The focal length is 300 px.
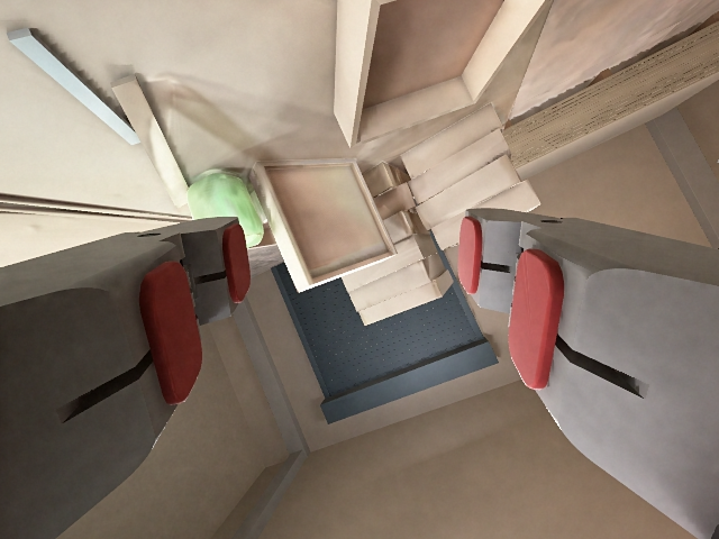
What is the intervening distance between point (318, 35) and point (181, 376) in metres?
0.331

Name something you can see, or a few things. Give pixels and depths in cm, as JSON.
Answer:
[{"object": "pale blue strip", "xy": [37, 55], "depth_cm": 20.2}, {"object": "flat wooden stick", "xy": [129, 99], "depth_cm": 25.6}, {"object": "wooden box", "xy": [335, 241], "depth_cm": 49.6}]

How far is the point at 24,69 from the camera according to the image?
0.694 ft

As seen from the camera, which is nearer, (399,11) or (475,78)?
(399,11)

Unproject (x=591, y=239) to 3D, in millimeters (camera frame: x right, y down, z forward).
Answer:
(51, -7, 65)

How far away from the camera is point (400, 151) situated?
63.4cm

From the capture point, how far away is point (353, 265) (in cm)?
48.8

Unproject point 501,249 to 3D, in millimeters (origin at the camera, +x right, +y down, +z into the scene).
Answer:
(51, -7, 107)

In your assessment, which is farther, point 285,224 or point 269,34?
point 285,224

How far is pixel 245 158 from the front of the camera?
0.426m

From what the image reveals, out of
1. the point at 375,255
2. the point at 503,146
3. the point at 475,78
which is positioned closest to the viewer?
the point at 475,78

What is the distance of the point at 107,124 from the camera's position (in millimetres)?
274

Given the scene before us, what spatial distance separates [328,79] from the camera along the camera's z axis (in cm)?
34.6

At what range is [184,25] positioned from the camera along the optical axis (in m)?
0.228

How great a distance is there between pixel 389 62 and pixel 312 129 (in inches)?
5.45

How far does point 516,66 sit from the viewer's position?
19.74 inches

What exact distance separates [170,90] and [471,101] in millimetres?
374
